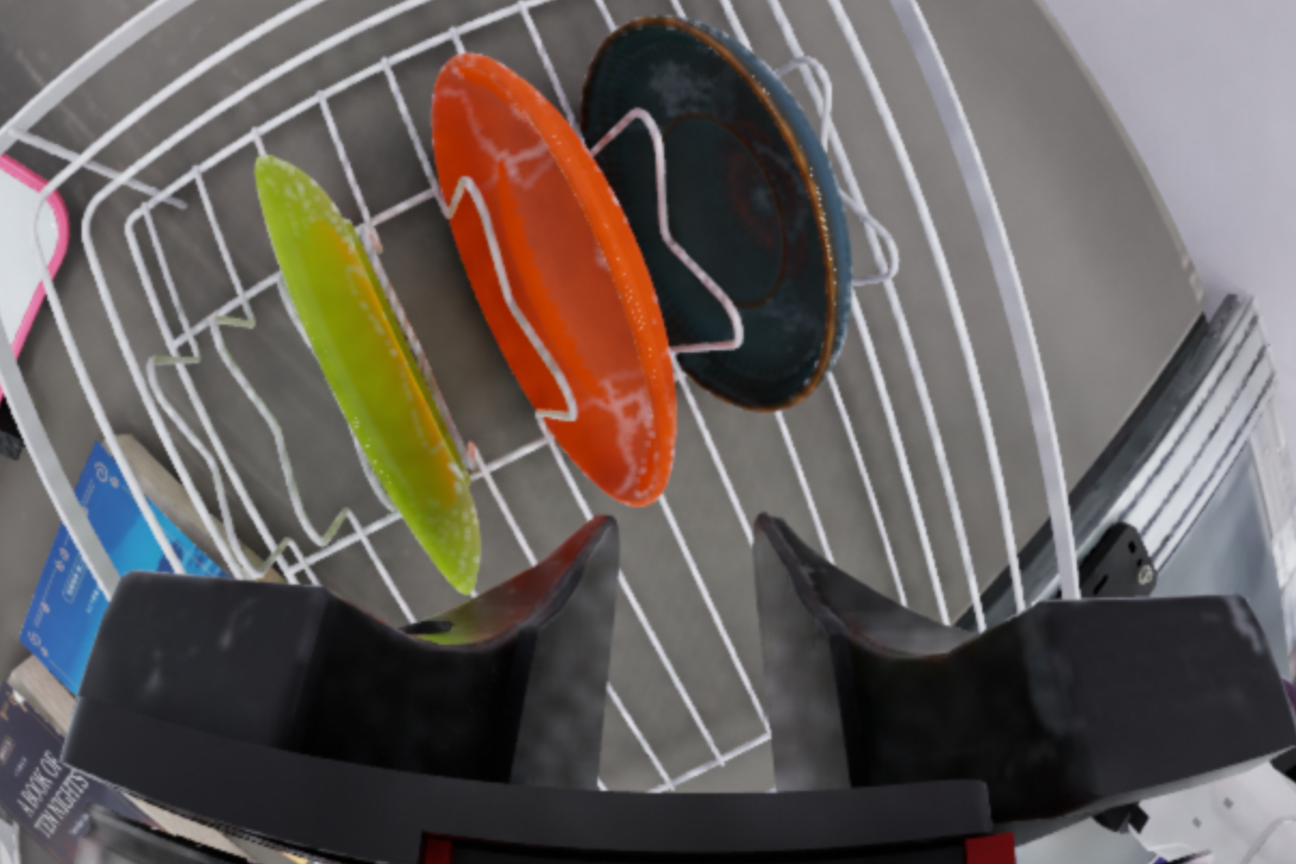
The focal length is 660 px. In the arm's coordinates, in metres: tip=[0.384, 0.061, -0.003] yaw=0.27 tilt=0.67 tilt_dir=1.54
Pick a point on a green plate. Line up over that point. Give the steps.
Green plate: pixel (344, 282)
Spot straight below the gripper: (663, 474)
Gap right in the image ≈ -0.075 m
Gap up in the image ≈ 0.053 m
Image right, in the arm's axes = (cos(yaw), sin(yaw)) = (cos(0.27), sin(0.27)) = (0.964, 0.267)
Image up, in the arm's axes = (-sin(yaw), cos(yaw)) = (-0.267, 0.964)
Move = gap right × image right + gap up × image up = -0.075 × (0.964, 0.267) + 0.053 × (-0.267, 0.964) = (-0.086, 0.031) m
New position = tip + move = (0.384, 0.061) + (-0.086, 0.031) = (0.298, 0.092) m
Distance to move = √((-0.086)² + 0.031²) = 0.091 m
Lined up to begin with (within 0.02 m)? 0.091 ≥ 0.02, so no
